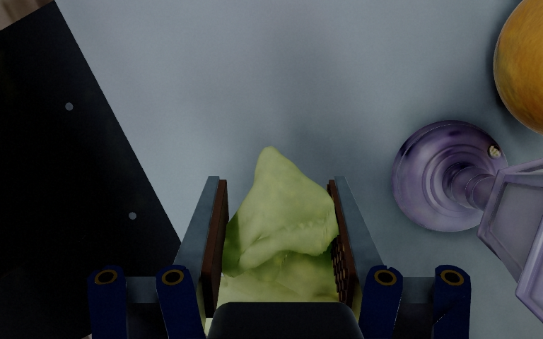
- lateral gap from the jaws to the purple lantern lamp near <469, 176> (cm; use signs: + is right): +11
- remaining stroke from the jaw tips to the purple lantern lamp near <469, 176> (cm): 6
